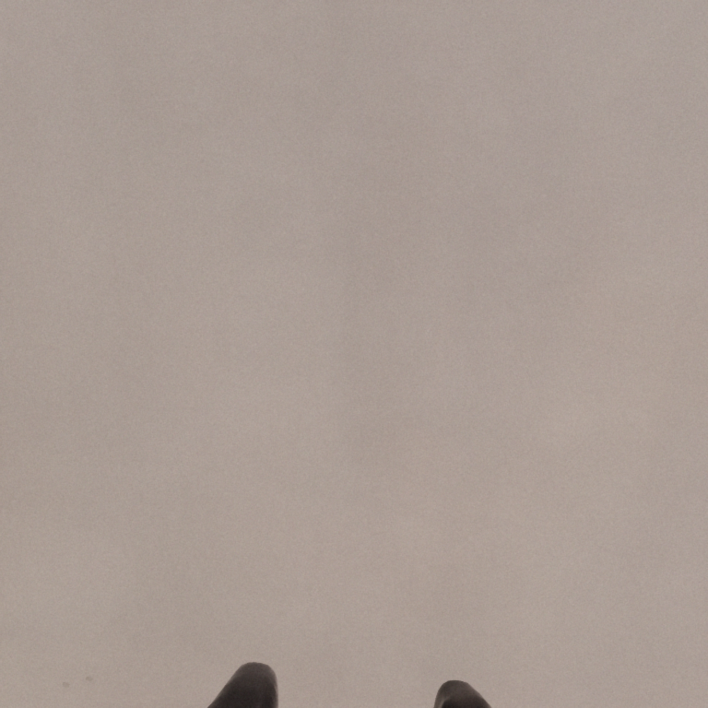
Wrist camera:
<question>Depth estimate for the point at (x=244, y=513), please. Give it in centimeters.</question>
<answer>38.3</answer>
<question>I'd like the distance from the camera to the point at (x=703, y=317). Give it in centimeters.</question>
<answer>34.5</answer>
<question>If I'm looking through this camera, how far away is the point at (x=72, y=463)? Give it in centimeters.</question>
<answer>38.1</answer>
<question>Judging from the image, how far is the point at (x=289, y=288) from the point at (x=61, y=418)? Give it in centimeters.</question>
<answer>11.9</answer>
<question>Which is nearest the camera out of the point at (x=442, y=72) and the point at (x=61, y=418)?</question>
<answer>point at (x=442, y=72)</answer>
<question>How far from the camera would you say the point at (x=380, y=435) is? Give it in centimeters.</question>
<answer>36.8</answer>
